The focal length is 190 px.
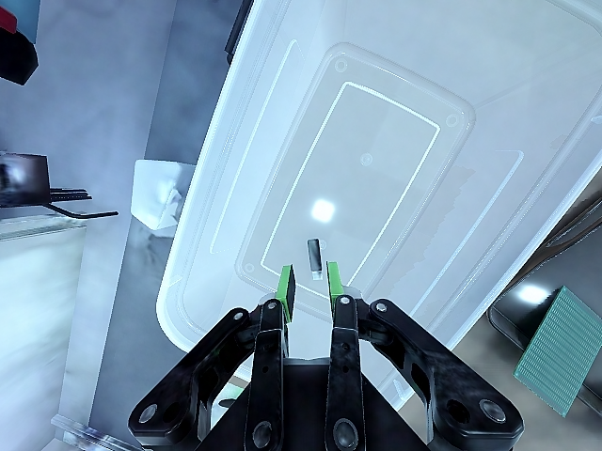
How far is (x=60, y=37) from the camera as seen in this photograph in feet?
3.483

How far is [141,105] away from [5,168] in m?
0.641

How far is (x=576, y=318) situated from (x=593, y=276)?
0.168ft

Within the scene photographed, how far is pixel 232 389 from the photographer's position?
462 millimetres

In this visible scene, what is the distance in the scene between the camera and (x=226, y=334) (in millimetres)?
98

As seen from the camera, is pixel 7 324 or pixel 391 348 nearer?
pixel 391 348

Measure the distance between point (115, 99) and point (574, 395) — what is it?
1.887 m

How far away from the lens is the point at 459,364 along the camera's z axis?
7.2cm

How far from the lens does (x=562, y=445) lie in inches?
10.50

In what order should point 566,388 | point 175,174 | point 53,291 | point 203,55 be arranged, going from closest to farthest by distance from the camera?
1. point 566,388
2. point 175,174
3. point 203,55
4. point 53,291

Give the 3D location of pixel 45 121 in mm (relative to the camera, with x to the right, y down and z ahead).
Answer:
(-1564, -637, 1162)

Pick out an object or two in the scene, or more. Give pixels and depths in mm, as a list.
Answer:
- green circuit board [566,334]: 217 mm
- memory stick [315,263]: 233 mm

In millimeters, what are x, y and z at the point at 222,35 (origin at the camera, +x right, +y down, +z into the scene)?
(-410, -995, 991)

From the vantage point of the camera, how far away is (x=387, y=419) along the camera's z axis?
6.3 cm

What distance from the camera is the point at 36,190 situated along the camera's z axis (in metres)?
0.948

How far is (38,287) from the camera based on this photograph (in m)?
1.150

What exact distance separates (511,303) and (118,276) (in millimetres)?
1911

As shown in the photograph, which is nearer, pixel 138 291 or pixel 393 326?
pixel 393 326
